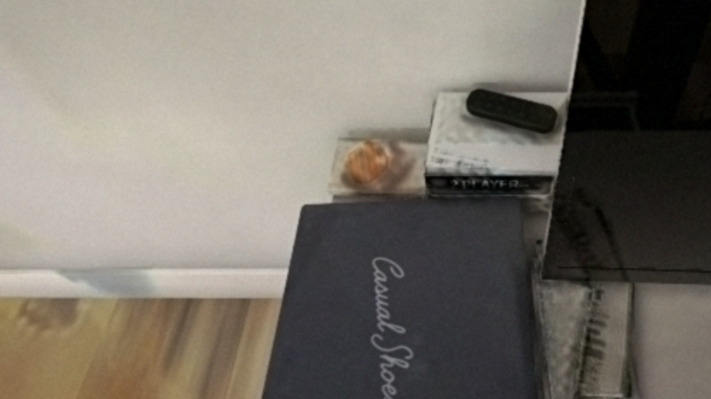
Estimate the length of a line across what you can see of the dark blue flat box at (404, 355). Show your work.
True size ≈ 27.1 cm
Endpoints: (270, 355), (534, 355)
Size in the image = 534 − 270 = 264 px
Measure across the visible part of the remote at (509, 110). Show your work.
True size ≈ 11.4 cm
Endpoints: (466, 99), (557, 122)
Size in the image = √((557 − 466)² + (122 − 99)²) = 94 px
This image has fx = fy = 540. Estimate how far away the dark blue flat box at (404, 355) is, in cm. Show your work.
Distance = focal length × true size ÷ size in the image = 540 × 27.1 ÷ 264 = 55.4 cm
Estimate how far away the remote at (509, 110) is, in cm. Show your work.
Distance = focal length × true size ÷ size in the image = 540 × 11.4 ÷ 94 = 65.5 cm
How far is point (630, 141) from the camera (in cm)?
40.0
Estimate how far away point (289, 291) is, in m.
0.60
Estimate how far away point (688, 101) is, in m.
0.36
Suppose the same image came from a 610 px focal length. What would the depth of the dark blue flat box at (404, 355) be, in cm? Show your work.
Distance = focal length × true size ÷ size in the image = 610 × 27.1 ÷ 264 = 62.6 cm
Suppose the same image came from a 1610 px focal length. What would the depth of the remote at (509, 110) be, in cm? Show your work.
Distance = focal length × true size ÷ size in the image = 1610 × 11.4 ÷ 94 = 195.3 cm
